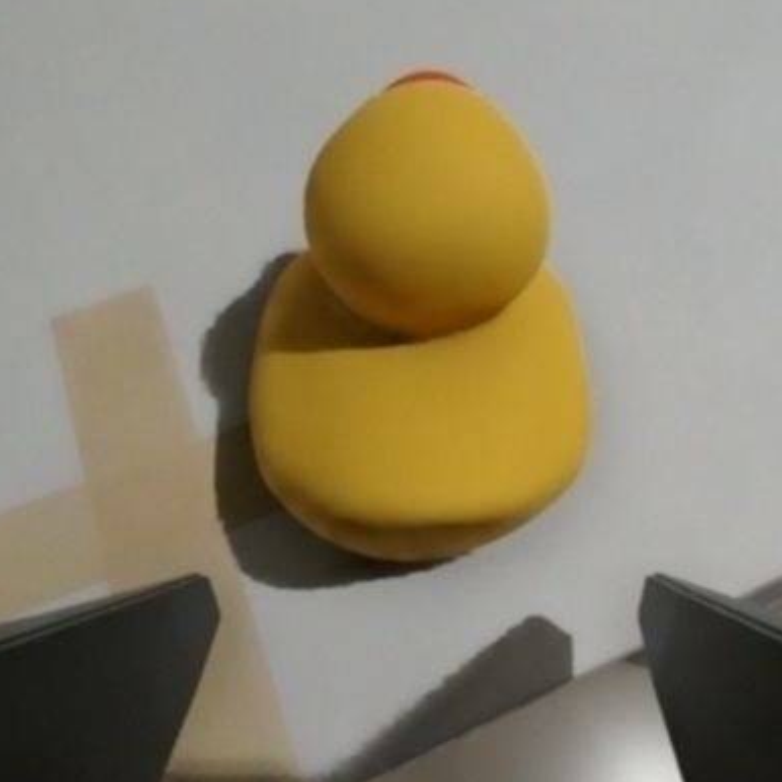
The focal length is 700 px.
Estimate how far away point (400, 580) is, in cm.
14.5
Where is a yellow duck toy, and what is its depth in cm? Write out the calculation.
Pixel: (432, 242)
Opposite edges: (360, 107), (449, 554)
Size in pixels = √((449 − 360)² + (554 − 107)²) = 456 px
Actual size ≈ 7.8 cm
Depth = focal length × actual size / size in pixels = 700 × 7.8 / 456 = 12.0 cm
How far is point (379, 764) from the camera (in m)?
0.128
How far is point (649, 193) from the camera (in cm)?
20.8
